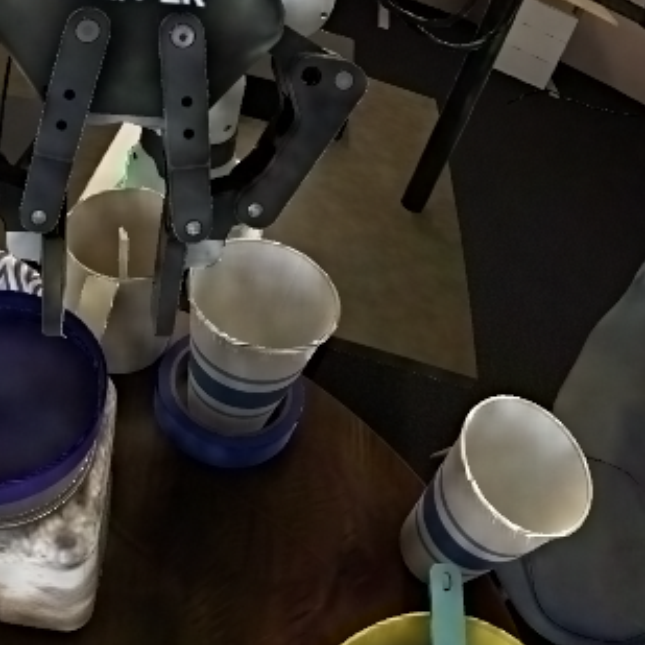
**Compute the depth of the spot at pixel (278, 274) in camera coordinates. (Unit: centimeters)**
The camera is 40.5 cm from the spot at pixel (278, 274).

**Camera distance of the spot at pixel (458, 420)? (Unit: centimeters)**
The camera is 200.0 cm from the spot at pixel (458, 420).

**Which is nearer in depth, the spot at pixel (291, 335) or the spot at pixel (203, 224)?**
Pretty sure it's the spot at pixel (203, 224).

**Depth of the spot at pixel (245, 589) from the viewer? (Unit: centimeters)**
Looks like 35.8 cm.

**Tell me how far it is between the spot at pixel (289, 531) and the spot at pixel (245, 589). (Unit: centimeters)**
4.9 cm

